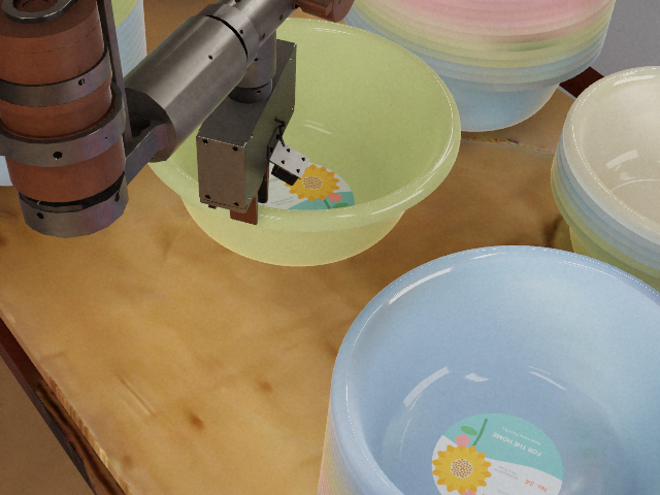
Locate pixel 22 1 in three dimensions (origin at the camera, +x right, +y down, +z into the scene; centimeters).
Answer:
(-16.9, -13.5, 67.4)

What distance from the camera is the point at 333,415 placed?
98.2 cm

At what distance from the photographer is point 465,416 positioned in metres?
1.14

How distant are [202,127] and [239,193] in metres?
0.07

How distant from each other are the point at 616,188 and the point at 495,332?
456 millimetres

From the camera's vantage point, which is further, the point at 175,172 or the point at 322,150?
the point at 322,150

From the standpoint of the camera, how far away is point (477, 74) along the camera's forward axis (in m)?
1.53

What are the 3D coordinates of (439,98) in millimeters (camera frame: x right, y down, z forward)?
(120, -162, 1339)

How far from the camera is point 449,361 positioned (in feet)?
3.79

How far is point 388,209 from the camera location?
1208 mm

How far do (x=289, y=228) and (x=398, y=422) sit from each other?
21.6cm

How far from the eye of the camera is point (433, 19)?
149.0 cm

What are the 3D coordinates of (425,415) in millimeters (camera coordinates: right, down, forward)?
(88, 155, 1135)

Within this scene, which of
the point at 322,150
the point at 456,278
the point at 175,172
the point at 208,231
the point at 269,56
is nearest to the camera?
the point at 269,56

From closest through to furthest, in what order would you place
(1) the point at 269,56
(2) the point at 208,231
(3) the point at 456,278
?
(1) the point at 269,56, (3) the point at 456,278, (2) the point at 208,231

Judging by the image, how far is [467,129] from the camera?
1.65 metres

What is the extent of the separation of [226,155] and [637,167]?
701 mm

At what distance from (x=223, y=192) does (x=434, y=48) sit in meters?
0.53

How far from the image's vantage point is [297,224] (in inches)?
46.70

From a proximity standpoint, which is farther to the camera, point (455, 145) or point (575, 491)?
point (455, 145)

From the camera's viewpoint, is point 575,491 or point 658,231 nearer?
point 575,491

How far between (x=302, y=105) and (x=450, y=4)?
0.21 metres

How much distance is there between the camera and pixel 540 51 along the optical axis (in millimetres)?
1513
